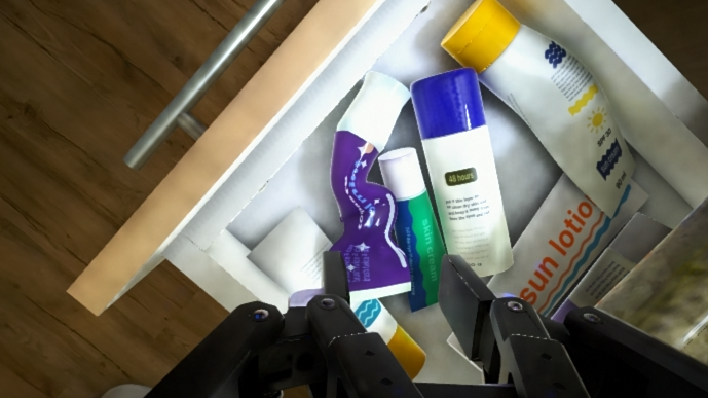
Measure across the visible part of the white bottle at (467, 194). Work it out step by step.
Actual size ≈ 8.3 cm
Edge pixels: (454, 133), (486, 275)
Size in pixels = √((486 - 454)² + (275 - 133)²) = 146 px
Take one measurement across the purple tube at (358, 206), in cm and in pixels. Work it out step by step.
Actual size ≈ 10.1 cm
Edge pixels: (344, 130), (376, 298)
Size in pixels = √((376 - 344)² + (298 - 130)²) = 171 px
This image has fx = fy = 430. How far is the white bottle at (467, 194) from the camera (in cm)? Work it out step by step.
Distance from the camera = focal length · actual size / size in pixels = 430 · 8.3 / 146 = 24.4 cm
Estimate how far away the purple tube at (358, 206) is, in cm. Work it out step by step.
Distance from the camera = focal length · actual size / size in pixels = 430 · 10.1 / 171 = 25.4 cm
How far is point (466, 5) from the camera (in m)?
0.260
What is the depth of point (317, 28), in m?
0.180
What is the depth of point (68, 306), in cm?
101.8
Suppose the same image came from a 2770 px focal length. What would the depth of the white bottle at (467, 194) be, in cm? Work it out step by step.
Distance from the camera = focal length · actual size / size in pixels = 2770 · 8.3 / 146 = 157.5 cm
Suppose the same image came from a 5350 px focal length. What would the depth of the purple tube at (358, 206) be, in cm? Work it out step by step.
Distance from the camera = focal length · actual size / size in pixels = 5350 · 10.1 / 171 = 316.0 cm
